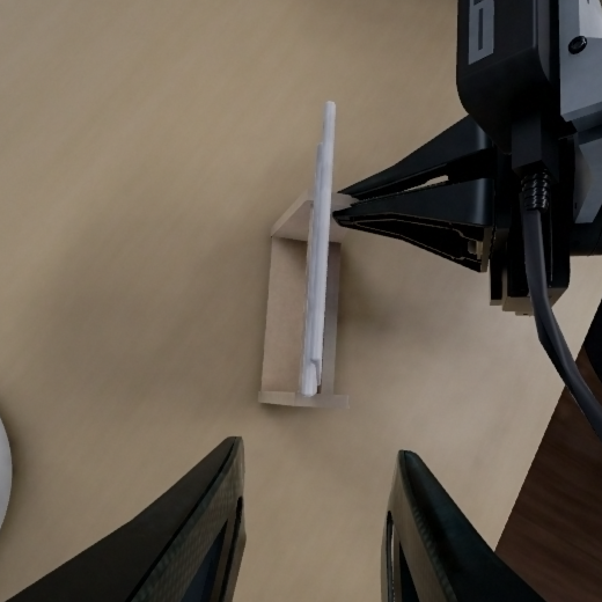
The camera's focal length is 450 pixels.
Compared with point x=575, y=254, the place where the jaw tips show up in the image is lower.
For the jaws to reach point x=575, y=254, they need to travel 106 millimetres to the right, 7 millimetres up and 125 millimetres forward.
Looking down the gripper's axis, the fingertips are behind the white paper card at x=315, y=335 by 39 millimetres.
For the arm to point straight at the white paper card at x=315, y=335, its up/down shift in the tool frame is 11 millimetres up.
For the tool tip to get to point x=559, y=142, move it 87 millimetres to the right, 52 millimetres up and 123 millimetres forward.
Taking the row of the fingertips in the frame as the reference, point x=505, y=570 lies below it.
